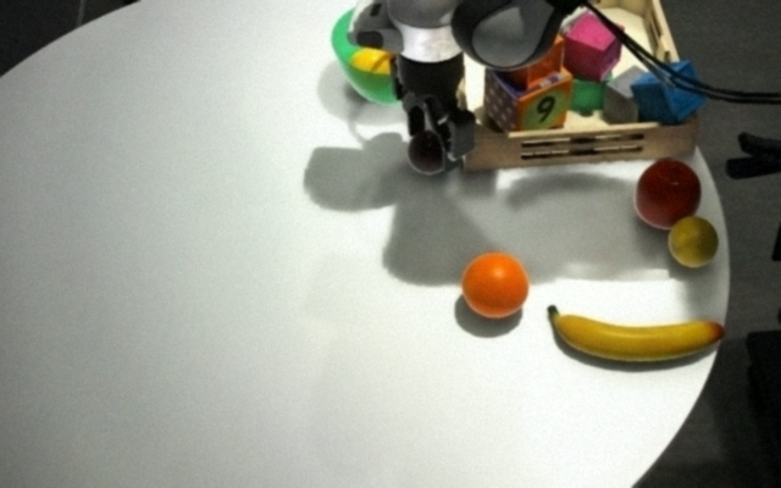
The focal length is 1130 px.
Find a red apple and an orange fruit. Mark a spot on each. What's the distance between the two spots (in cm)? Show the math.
Red apple: pixel (668, 192), depth ≈ 125.8 cm
Orange fruit: pixel (497, 298), depth ≈ 118.7 cm
Offset across the image ≈ 22.8 cm
Depth offset = 125.8 - 118.7 = 7.1 cm
Total distance = √(offset across the image² + depth offset²) = √(22.8² + 7.1²) = 23.9 cm
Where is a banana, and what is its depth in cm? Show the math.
Position in the image: (592, 343)
Opposite edges: (557, 329), (709, 345)
Size in the image = √((709 - 557)² + (345 - 329)²) = 153 px
Physical size ≈ 15.8 cm
Depth = focal length × physical size / size in the image = 1130 × 15.8 / 153 = 116.7 cm
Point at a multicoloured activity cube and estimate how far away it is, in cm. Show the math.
Position in the image: (513, 100)
Opposite edges: (483, 100), (569, 98)
Size in the image = √((569 - 483)² + (100 - 98)²) = 86 px
Physical size ≈ 10.9 cm
Depth = focal length × physical size / size in the image = 1130 × 10.9 / 86 = 143.2 cm
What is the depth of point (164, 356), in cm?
122.3
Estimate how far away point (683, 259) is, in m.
1.242
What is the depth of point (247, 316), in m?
1.253
